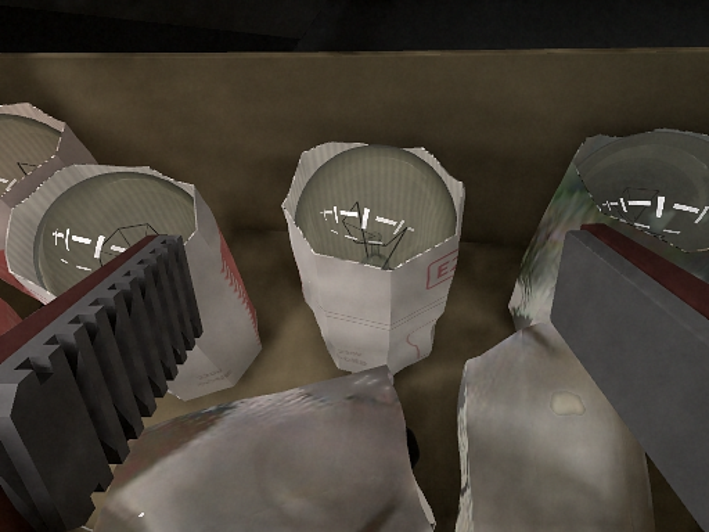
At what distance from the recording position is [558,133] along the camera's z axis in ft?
0.489

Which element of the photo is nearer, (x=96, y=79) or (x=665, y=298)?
(x=665, y=298)

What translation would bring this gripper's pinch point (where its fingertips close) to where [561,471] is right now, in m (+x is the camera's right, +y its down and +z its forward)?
(0.047, 0.047, 0.026)

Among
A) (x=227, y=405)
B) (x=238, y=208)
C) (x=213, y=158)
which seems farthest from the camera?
(x=238, y=208)

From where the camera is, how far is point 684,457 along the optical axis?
1.78 inches

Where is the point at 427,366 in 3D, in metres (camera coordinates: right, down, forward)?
(0.029, 0.040, 0.169)

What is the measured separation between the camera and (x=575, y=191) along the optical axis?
4.59 inches

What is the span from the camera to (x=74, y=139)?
143mm

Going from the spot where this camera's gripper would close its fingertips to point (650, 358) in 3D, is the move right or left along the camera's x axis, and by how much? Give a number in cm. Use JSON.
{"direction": "right", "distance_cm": 3.2}

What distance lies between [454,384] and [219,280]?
9.8 cm

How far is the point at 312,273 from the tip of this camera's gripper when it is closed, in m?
0.040

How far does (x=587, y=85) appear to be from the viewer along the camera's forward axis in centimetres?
13.3

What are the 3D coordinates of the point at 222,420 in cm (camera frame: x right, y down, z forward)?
(-3.7, 4.3, 11.9)

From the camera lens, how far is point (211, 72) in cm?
14.5

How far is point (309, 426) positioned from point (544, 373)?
65 mm

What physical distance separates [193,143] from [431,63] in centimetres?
9.9

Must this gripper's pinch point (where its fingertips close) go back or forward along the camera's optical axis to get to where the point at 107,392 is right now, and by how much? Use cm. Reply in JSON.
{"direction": "back", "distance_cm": 2.5}

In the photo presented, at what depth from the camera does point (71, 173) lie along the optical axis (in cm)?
12.4

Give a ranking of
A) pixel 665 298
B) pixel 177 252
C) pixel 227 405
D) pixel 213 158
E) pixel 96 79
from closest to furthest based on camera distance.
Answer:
pixel 665 298 → pixel 177 252 → pixel 227 405 → pixel 96 79 → pixel 213 158

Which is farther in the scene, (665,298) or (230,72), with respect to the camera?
(230,72)

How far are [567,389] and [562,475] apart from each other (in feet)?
0.071

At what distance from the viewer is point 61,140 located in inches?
5.27

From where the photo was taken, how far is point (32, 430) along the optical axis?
0.040 m

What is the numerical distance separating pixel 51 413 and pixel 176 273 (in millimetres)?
31

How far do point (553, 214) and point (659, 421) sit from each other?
0.090m

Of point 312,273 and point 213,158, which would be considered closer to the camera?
point 312,273

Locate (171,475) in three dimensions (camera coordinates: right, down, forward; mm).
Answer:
(-46, 52, 105)
